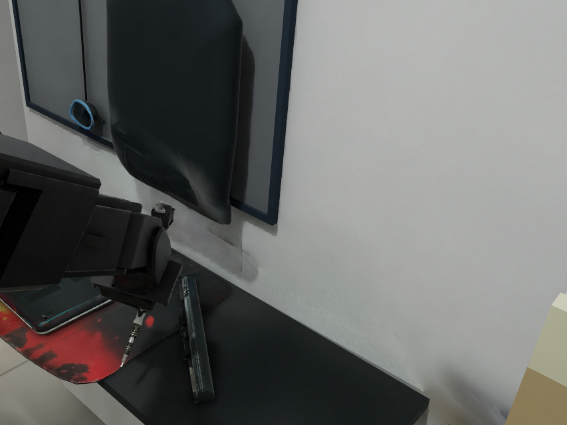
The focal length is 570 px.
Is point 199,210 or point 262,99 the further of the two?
point 199,210

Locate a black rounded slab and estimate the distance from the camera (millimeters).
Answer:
(169,133), 870 millimeters

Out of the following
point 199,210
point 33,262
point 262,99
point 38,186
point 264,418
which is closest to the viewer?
point 38,186

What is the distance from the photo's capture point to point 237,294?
1.02m

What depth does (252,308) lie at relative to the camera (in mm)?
986

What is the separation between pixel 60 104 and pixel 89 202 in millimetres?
873

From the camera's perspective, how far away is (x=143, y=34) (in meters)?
0.83

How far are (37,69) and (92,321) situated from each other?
632mm

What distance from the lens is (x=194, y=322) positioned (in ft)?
2.97

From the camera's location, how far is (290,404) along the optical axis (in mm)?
804

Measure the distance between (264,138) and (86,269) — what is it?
42.0 centimetres

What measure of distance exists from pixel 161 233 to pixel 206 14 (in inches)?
12.25

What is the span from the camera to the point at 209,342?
901 millimetres

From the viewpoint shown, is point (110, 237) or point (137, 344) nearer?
point (110, 237)

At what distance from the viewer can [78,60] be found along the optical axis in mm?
1119

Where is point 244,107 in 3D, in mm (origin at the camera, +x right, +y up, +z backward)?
(-59, 161, -869)

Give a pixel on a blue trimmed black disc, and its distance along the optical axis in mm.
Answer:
[85,110], 1102 mm

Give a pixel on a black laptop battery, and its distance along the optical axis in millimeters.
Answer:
[198, 376], 808 millimeters

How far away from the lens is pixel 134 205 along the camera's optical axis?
0.58 meters

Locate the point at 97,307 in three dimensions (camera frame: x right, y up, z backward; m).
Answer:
(-0.312, -0.160, -0.938)
